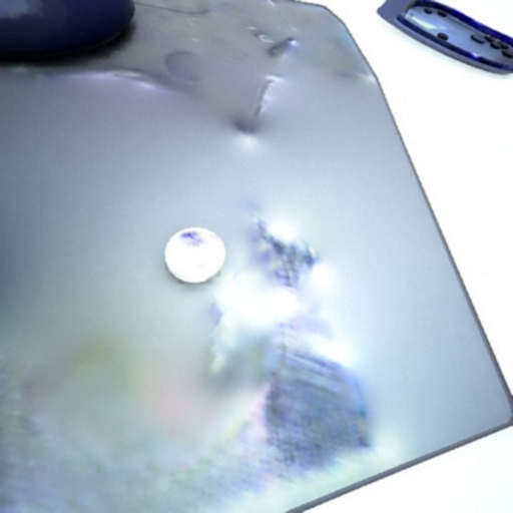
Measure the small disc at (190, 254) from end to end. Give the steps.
True span: about 2.0 cm
Endpoints: (165, 254), (225, 254)
Span in pixels = 225 - 165 = 60 px
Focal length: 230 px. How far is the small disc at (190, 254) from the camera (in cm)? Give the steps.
Depth = focal length * true span / span in pixels = 230 * 2.0 / 60 = 7.7 cm
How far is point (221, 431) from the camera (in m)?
0.064
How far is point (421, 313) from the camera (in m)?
0.092
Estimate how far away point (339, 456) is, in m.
0.066
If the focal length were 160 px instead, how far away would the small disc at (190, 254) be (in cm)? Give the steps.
Depth = focal length * true span / span in pixels = 160 * 2.0 / 60 = 5.3 cm
